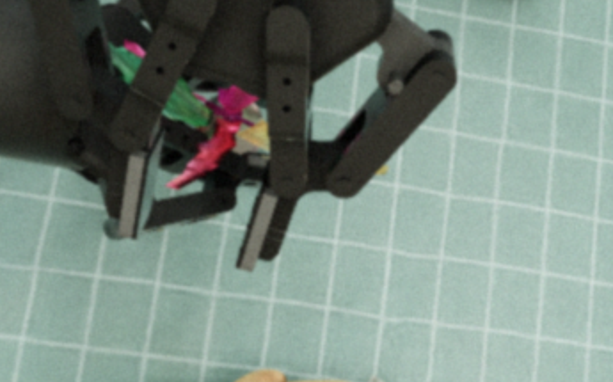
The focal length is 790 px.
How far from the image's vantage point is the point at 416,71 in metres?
0.24

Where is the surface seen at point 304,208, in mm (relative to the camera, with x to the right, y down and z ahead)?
(-1, 13, 552)

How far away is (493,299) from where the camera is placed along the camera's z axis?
554 millimetres

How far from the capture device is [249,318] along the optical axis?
52.7 centimetres

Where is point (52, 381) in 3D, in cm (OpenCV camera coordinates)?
(-16.1, 12.0, 49.9)

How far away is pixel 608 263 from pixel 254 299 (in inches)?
10.27

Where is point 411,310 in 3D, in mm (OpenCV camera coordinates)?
(73, 83, 544)

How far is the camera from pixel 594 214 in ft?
1.91

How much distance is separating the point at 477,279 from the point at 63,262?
0.28 metres

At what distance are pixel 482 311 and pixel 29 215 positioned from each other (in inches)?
12.34

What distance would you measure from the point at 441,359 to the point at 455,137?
162 mm

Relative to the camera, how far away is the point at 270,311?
0.53 metres

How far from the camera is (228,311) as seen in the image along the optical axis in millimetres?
526

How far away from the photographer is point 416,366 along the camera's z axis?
0.53 meters

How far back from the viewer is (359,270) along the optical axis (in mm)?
546

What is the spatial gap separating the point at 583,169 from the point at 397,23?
395 mm

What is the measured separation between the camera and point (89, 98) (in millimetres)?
257
